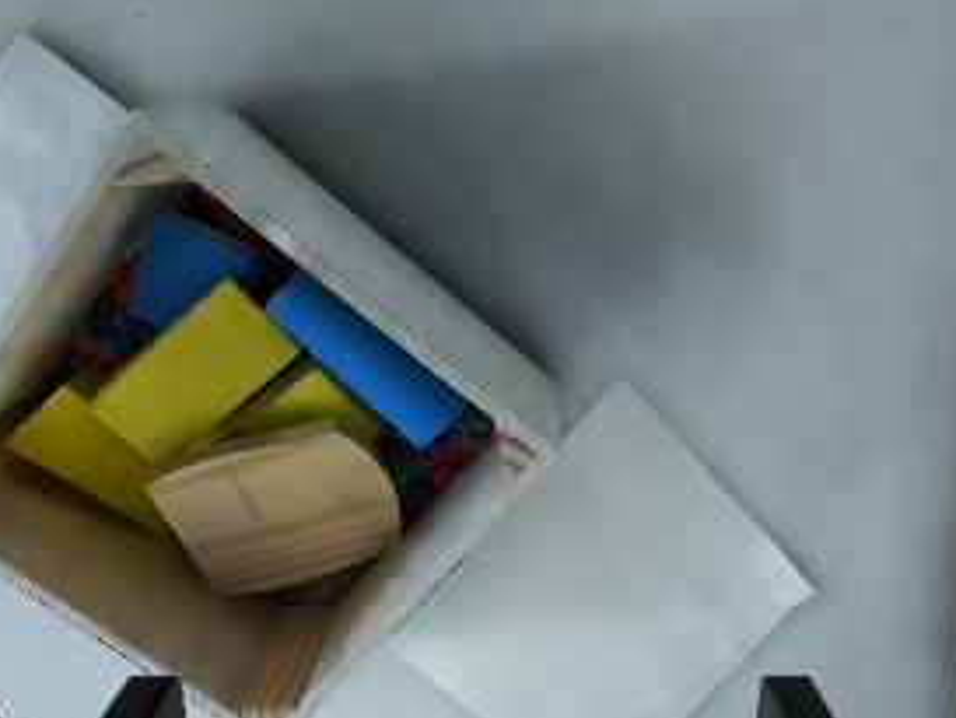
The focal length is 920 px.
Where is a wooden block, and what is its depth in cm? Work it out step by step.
Position in the image: (267, 492)
Edges: (178, 535), (391, 474)
Size in the image = sqrt((391 - 178)**2 + (535 - 474)**2) = 222 px
Physical size ~ 7.0 cm
Distance = focal length * physical size / size in the image = 920 * 7.0 / 222 = 29.0 cm
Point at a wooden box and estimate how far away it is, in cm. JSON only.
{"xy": [260, 646], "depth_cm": 30.9}
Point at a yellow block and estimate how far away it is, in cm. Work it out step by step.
Position in the image: (173, 401)
Edges: (157, 335), (227, 416)
Size in the image = sqrt((227 - 157)**2 + (416 - 335)**2) = 107 px
Physical size ~ 3.0 cm
Distance = focal length * physical size / size in the image = 920 * 3.0 / 107 = 25.8 cm
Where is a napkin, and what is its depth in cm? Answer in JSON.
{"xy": [618, 653], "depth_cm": 33.3}
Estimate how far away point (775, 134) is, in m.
0.267
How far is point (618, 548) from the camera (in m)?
0.318
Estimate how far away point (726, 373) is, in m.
0.294
